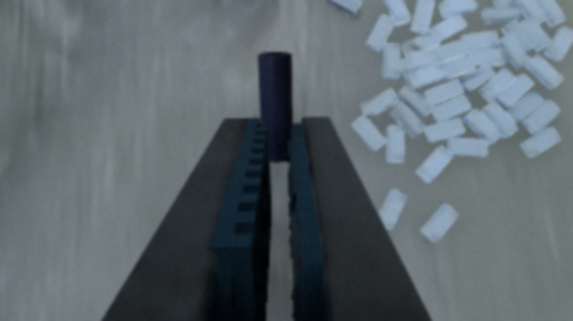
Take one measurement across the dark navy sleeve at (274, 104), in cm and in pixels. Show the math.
True size ≈ 2.1 cm
Opposite edges: (274, 52), (274, 163)
Size in pixels = 163 - 52 = 111 px
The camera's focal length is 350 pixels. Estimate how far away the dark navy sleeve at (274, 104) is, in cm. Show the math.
Depth = focal length × true size / size in pixels = 350 × 2.1 / 111 = 6.6 cm
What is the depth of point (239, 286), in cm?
3.5
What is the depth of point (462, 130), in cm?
11.9
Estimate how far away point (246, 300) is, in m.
0.035
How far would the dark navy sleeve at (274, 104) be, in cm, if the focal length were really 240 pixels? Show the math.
Depth = focal length × true size / size in pixels = 240 × 2.1 / 111 = 4.5 cm
